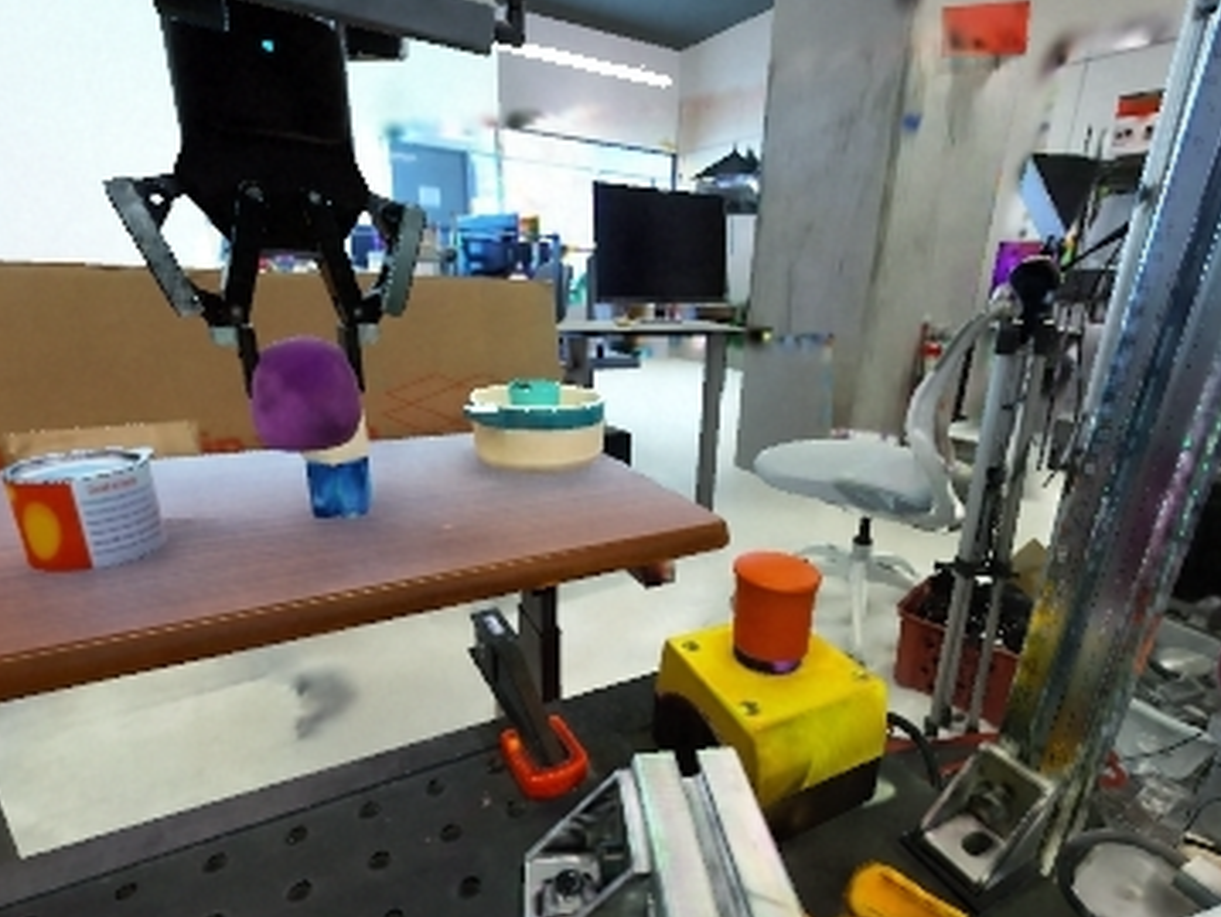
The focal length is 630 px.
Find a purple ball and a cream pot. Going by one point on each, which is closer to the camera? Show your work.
Purple ball: pixel (305, 369), depth ≈ 32.1 cm
Cream pot: pixel (506, 427), depth ≈ 53.7 cm
Comparison: 32.1 < 53.7
Answer: purple ball
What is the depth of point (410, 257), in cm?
34.6
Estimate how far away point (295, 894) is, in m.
0.22
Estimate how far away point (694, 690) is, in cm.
27.4
